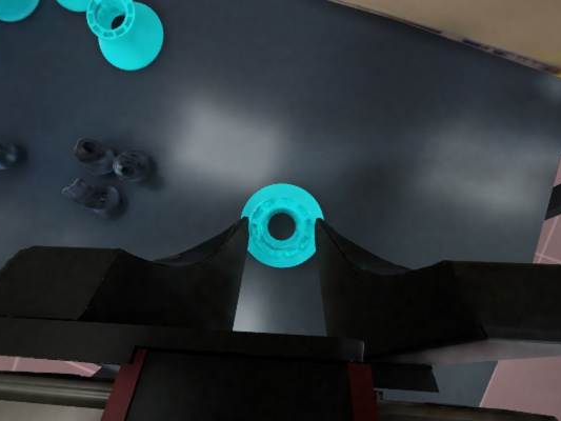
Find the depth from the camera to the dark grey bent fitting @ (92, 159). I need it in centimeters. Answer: About 17.8 cm
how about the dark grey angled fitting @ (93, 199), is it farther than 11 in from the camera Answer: No
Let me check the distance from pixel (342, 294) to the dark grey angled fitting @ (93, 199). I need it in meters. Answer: About 0.209 m
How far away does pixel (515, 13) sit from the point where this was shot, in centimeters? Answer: About 17.2 cm
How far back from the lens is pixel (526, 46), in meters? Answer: About 0.191 m
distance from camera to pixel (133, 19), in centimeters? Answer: About 18.1 cm
